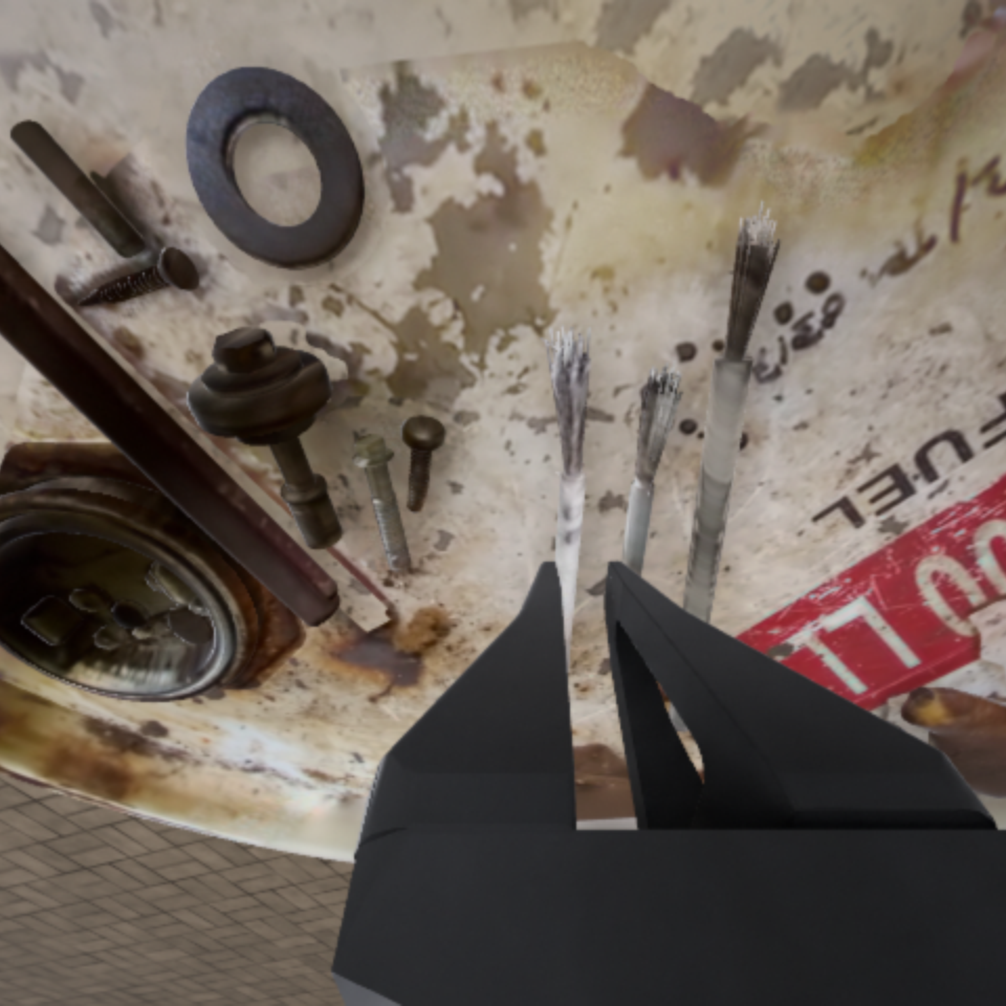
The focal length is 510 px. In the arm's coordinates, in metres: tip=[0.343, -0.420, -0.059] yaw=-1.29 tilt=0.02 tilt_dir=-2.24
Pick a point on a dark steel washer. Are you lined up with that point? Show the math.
Dark steel washer: pixel (340, 187)
Spot straight below the gripper: (576, 564)
Offset right in the image: about -0.046 m
Offset up in the image: about 0.082 m
Image right, in the arm's axes = (cos(yaw), sin(yaw)) = (cos(-1.29), sin(-1.29)) = (0.277, -0.961)
Image up, in the arm's axes = (-sin(yaw), cos(yaw)) = (0.961, 0.277)
Move = offset right * image right + offset up * image up = -0.046 * (0.277, -0.961) + 0.082 * (0.961, 0.277) = (0.066, 0.067) m
Goal = tip + move = (0.343, -0.420) + (0.066, 0.067) = (0.409, -0.353) m
Distance to move = sqrt(0.066^2 + 0.067^2) = 0.094 m
Lined up (within 0.02 m)? 0.094 >= 0.02, so no
